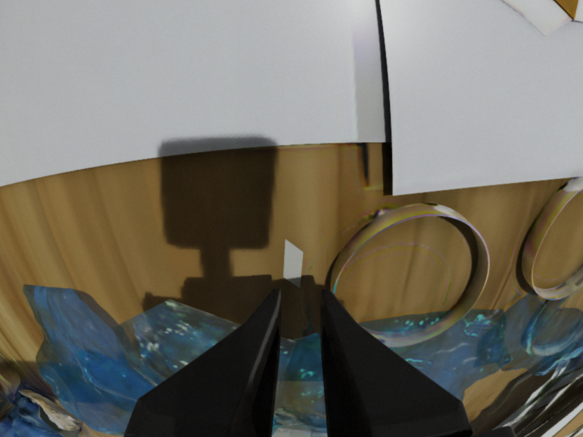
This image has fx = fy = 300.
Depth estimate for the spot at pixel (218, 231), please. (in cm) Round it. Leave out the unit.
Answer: 12
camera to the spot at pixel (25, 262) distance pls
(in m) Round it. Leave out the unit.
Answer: 0.14
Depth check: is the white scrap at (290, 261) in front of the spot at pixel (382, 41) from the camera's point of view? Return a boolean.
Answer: False
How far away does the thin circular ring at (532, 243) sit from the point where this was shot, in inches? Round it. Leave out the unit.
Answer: 5
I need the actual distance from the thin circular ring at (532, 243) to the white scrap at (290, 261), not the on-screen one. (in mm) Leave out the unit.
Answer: 126
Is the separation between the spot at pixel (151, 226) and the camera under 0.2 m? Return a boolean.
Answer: True
